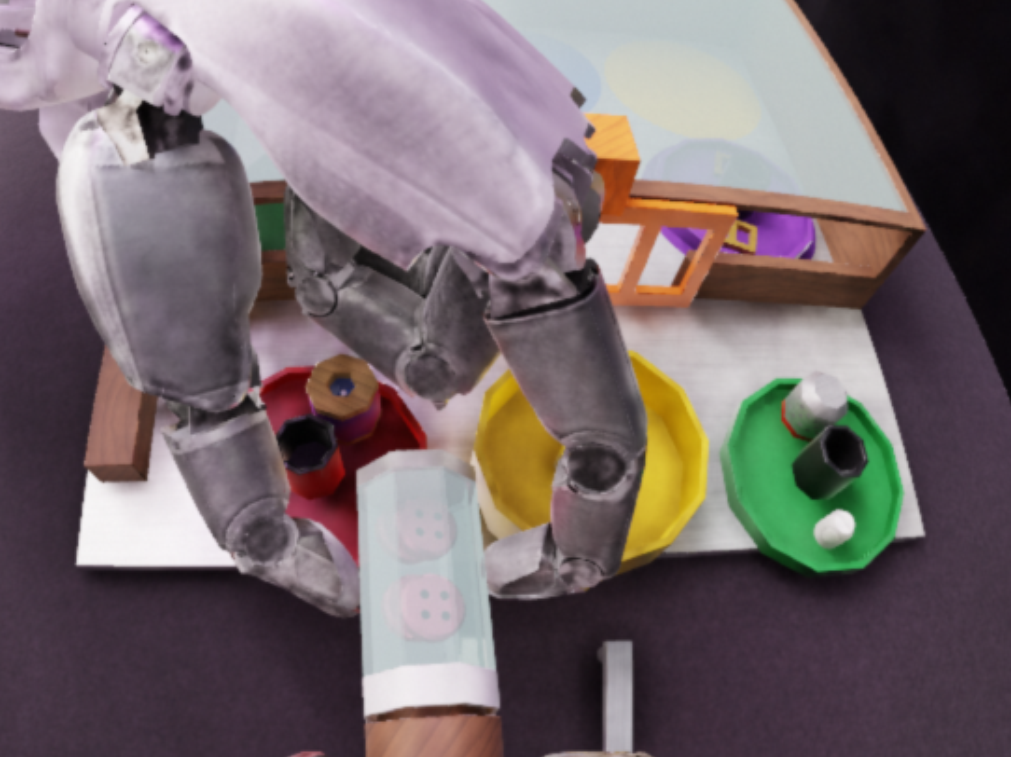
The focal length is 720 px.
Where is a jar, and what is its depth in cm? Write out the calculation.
Location: (400, 536)
Opposite edges: (360, 588), (486, 580)
Size in pixels = sqrt((486 - 360)^2 + (588 - 580)^2) = 126 px
True size: about 3.0 cm
Distance = focal length * true size / size in pixels = 720 * 3.0 / 126 = 17.1 cm
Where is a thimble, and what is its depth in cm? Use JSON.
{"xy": [821, 403], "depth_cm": 22.1}
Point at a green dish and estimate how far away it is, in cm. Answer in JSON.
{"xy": [853, 493], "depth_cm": 23.2}
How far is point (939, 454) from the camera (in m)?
0.248
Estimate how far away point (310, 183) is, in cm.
11.2
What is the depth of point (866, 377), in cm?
25.3
